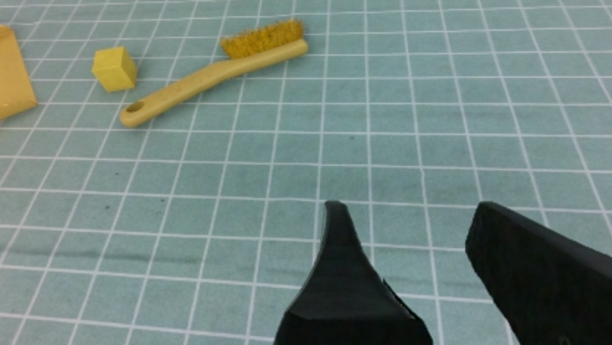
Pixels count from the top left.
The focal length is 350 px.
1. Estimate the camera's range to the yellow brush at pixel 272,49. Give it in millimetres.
roughly 403 mm
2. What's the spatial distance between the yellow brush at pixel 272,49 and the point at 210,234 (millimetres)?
roughly 226 mm
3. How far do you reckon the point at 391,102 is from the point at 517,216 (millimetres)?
roughly 279 mm
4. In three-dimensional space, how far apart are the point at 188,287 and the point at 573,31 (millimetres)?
roughly 498 mm
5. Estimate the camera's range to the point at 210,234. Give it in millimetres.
roughly 306 mm
